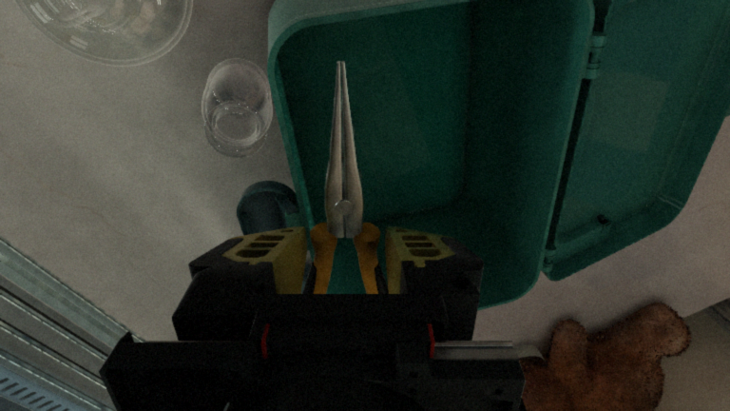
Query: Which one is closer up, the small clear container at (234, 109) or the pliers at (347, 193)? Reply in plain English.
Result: Looks like the pliers.
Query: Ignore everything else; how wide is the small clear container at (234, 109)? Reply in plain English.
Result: Maybe 1.6 in.
